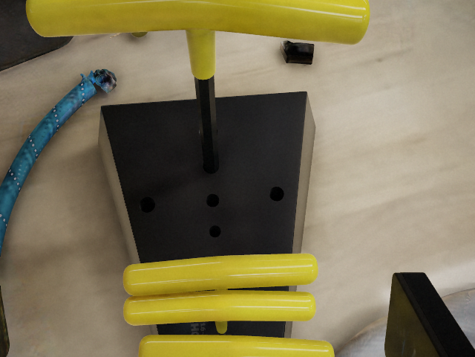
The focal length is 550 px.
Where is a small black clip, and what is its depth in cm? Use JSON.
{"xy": [291, 54], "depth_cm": 41.5}
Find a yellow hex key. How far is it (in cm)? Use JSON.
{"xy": [225, 279], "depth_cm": 21.9}
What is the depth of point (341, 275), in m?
0.350
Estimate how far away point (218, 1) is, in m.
0.200
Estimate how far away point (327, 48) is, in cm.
43.0
